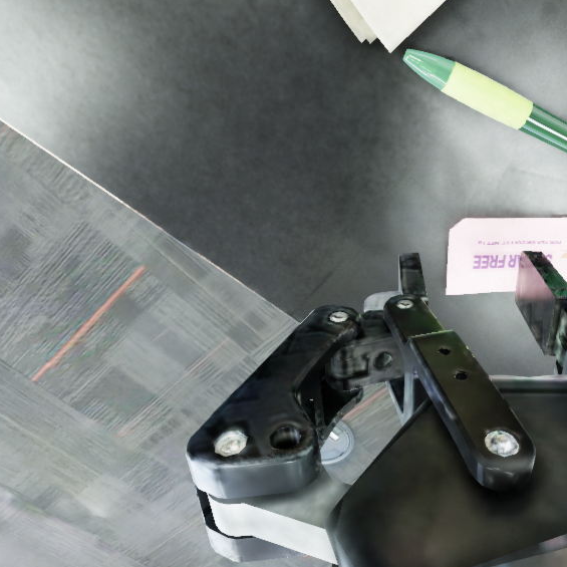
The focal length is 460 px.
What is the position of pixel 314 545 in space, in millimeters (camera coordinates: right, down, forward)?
(6, 46, 81)

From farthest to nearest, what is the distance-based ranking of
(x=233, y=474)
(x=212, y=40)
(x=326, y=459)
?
1. (x=326, y=459)
2. (x=212, y=40)
3. (x=233, y=474)

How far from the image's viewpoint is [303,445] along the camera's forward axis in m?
0.08

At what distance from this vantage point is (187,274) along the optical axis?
1398mm

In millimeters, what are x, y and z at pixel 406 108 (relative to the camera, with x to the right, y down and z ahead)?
(47, -65, 167)

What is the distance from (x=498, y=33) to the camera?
15.0cm

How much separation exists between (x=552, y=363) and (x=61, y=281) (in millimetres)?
1490

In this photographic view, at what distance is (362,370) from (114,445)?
1.85 m

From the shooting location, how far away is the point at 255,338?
1.46 meters

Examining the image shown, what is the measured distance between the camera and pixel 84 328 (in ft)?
5.12

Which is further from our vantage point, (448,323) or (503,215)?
(448,323)

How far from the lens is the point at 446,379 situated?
0.09 meters

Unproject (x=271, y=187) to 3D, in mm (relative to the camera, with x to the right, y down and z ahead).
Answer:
(-3, -39, 191)

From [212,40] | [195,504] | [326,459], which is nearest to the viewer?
[212,40]

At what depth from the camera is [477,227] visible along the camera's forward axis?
177mm

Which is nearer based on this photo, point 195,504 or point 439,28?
point 439,28

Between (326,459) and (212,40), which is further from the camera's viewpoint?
(326,459)

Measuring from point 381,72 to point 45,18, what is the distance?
0.385ft

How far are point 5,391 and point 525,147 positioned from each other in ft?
6.27

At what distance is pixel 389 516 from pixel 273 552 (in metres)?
0.03

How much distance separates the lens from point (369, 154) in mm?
177

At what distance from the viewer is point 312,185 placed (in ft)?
0.61

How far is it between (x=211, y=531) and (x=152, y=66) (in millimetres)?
157
